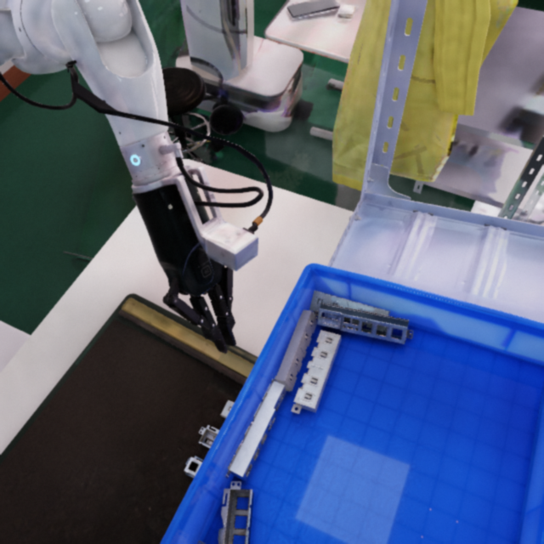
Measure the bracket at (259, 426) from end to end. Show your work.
Physical size ≈ 12.7 cm
Edge pixels: (235, 476), (281, 384)
Size in pixels = sqrt((281 - 235)^2 + (476 - 384)^2) = 103 px
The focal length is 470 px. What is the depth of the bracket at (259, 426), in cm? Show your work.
Depth = focal length * physical size / size in pixels = 470 * 12.7 / 103 = 58.0 cm
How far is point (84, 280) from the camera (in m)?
1.136
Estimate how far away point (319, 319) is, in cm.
68.4
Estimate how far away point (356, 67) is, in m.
1.188
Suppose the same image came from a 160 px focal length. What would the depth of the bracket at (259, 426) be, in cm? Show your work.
Depth = focal length * physical size / size in pixels = 160 * 12.7 / 103 = 19.7 cm
